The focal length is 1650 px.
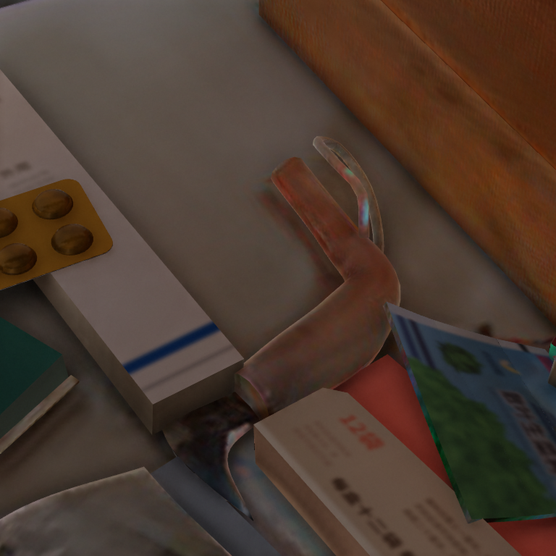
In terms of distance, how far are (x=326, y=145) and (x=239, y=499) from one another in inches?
5.23

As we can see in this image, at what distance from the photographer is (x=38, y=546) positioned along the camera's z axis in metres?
0.476

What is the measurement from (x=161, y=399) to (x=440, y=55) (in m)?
0.147

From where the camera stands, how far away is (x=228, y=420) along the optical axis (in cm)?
51.0

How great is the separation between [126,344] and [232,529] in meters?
0.068

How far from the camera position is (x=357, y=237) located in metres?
0.544

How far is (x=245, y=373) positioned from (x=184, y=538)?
6.2 cm

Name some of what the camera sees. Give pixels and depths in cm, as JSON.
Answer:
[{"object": "long white box", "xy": [157, 360], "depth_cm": 51.0}, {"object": "yellow blister pack", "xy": [45, 226], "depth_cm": 55.0}]

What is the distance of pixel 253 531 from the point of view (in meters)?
0.489

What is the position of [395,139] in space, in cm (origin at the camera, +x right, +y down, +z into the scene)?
(4.2, -5.0, 59.3)

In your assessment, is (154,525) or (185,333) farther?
(185,333)

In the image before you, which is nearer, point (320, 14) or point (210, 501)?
point (210, 501)

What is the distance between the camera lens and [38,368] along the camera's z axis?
0.513 metres

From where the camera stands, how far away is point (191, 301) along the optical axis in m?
0.526

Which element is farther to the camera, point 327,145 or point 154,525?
point 327,145

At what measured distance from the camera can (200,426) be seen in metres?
0.508

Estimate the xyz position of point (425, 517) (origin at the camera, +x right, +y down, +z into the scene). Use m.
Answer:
(0.041, 0.067, 0.464)

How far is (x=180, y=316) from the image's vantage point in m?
0.522
